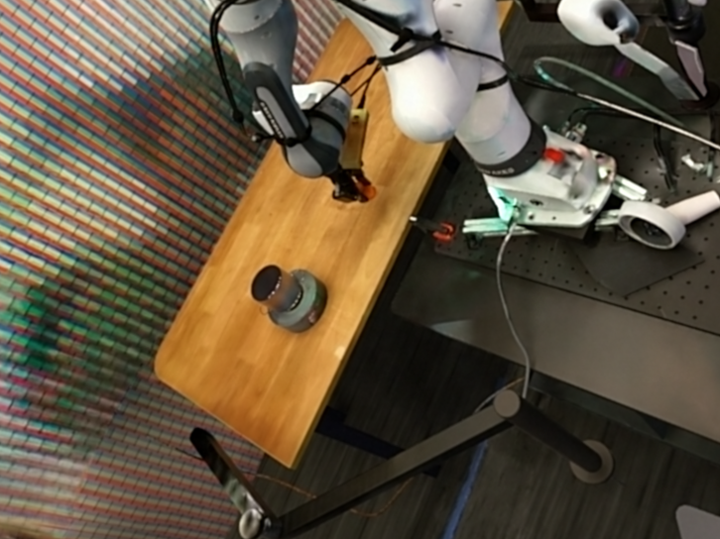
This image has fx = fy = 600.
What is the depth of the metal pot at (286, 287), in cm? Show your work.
Actual size ≈ 11.1 cm
Edge pixels: (250, 286), (299, 295)
Apparent size = √((299 - 250)² + (295 - 286)²) = 50 px
Depth = focal length × actual size / apparent size = 600 × 11.1 / 50 = 133.2 cm
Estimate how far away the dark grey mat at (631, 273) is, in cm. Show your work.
Actual size ≈ 9.4 cm
Edge pixels: (627, 295), (638, 241)
Apparent size = √((638 - 627)² + (295 - 241)²) = 55 px
Depth = focal length × actual size / apparent size = 600 × 9.4 / 55 = 102.5 cm
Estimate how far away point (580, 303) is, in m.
1.016
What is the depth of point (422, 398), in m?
1.944
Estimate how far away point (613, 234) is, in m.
1.020
